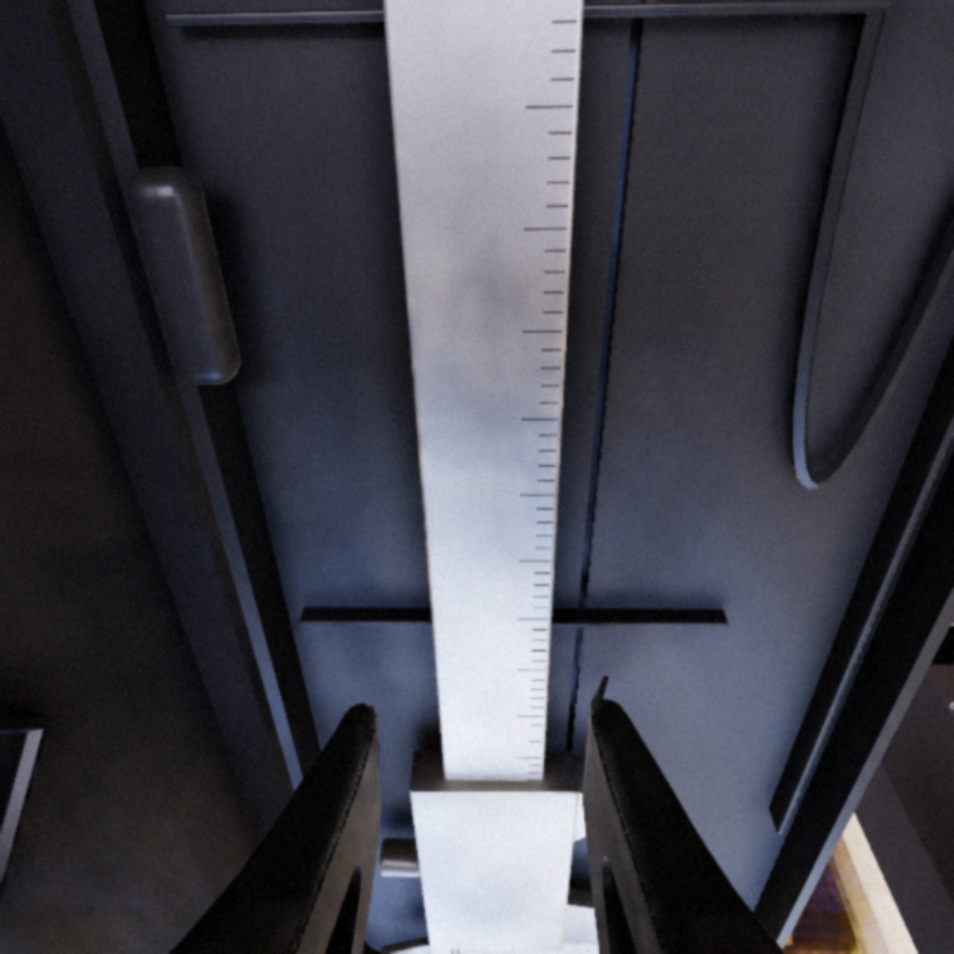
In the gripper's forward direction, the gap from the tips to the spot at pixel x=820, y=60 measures 7 mm.
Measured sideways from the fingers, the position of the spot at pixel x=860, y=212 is 36 mm right.
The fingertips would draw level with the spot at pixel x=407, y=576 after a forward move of 8 mm.
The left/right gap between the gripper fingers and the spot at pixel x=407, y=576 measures 11 mm left.
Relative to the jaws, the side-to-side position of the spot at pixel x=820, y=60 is 29 mm right.
